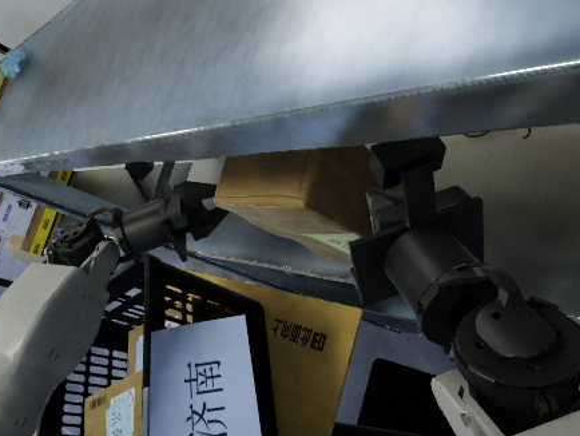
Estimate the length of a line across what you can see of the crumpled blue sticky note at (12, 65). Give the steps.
True size ≈ 4.6 cm
Opposite edges: (5, 76), (24, 48)
Apparent size = √((24 − 5)² + (76 − 48)²) = 34 px
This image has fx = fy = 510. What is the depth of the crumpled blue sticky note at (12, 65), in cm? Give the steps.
Depth = focal length × true size ÷ apparent size = 510 × 4.6 ÷ 34 = 69.0 cm
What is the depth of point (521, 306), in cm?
28.7
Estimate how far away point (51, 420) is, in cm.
89.0
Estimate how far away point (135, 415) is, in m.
0.769
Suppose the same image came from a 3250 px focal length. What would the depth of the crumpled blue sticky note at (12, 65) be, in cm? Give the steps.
Depth = focal length × true size ÷ apparent size = 3250 × 4.6 ÷ 34 = 439.7 cm
